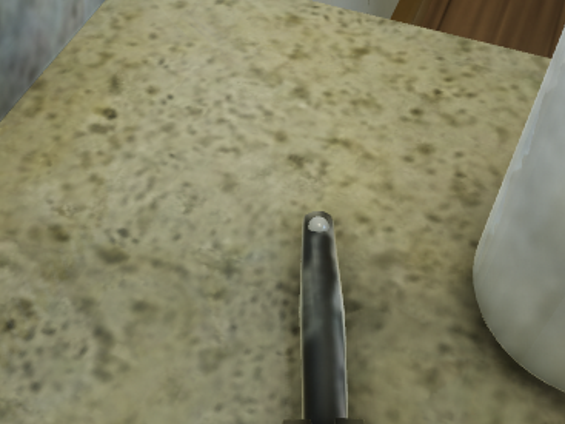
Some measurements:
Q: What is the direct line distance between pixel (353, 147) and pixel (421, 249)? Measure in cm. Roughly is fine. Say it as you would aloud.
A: Five centimetres
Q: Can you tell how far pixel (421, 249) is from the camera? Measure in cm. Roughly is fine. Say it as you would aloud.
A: Twenty-two centimetres
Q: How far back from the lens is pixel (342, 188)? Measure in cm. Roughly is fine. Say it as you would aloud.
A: Twenty-four centimetres
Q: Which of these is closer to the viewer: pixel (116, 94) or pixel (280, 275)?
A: Pixel (280, 275)
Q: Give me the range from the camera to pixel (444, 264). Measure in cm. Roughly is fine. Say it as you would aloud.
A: Twenty-two centimetres
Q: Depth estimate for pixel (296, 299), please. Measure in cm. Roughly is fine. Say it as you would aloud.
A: Twenty-one centimetres
